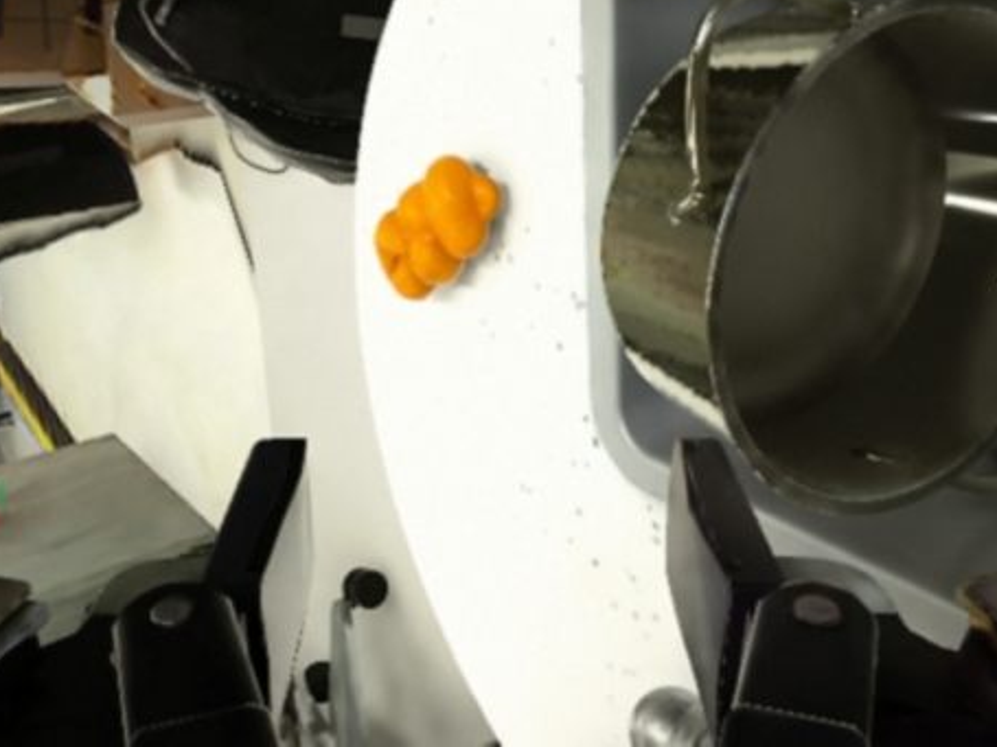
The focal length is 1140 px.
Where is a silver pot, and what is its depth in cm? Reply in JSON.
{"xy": [792, 202], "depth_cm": 33.5}
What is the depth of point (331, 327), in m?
1.890
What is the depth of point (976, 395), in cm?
31.8
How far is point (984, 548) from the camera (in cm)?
30.9
